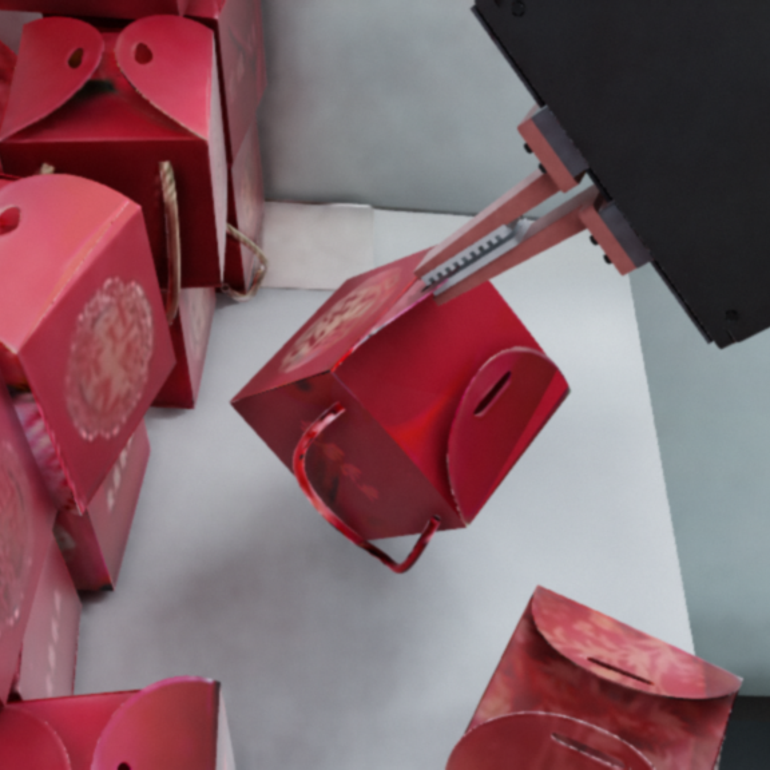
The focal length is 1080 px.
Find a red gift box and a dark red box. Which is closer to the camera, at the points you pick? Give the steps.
Red gift box: pixel (431, 391), depth ≈ 43.9 cm
Dark red box: pixel (173, 276), depth ≈ 51.4 cm
Comparison: 43.9 < 51.4
Answer: red gift box
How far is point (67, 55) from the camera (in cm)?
48.9
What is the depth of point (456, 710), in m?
0.51
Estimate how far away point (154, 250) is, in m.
0.52
